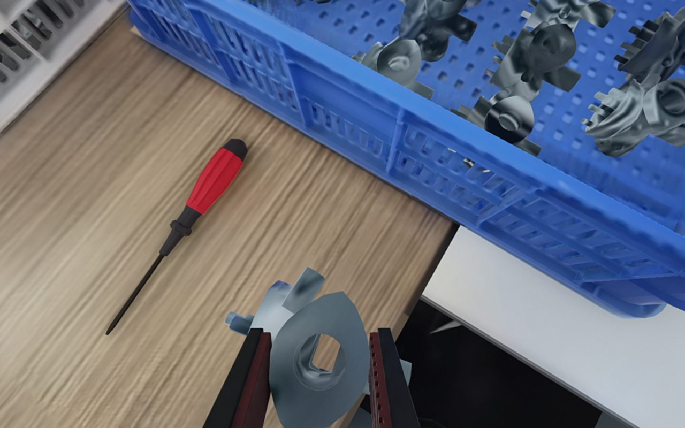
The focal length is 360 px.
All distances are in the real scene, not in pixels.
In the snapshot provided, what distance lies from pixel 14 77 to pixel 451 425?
0.81 metres

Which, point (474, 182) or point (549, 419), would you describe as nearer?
point (474, 182)

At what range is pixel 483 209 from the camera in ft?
0.98

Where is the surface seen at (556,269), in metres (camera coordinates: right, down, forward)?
(0.185, 0.048, 0.306)

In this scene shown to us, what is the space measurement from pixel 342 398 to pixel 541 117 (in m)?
0.35

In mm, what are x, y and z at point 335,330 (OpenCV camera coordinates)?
(-3, 42, 129)

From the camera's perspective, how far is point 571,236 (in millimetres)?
254

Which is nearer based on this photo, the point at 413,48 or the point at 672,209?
the point at 413,48

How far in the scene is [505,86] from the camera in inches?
13.46

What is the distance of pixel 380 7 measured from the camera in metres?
0.40

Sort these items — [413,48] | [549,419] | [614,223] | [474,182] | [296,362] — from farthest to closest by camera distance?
[549,419] → [413,48] → [474,182] → [614,223] → [296,362]

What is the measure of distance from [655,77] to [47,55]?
0.58 metres

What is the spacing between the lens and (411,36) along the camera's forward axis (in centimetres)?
35.3

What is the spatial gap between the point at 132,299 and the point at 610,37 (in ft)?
1.79

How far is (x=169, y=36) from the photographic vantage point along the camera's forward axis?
0.37 metres

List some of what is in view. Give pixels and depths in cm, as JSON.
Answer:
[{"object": "red handled screwdriver", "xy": [220, 162], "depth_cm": 32.6}]

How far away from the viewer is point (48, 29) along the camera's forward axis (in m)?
0.39

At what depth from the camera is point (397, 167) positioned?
0.33 m
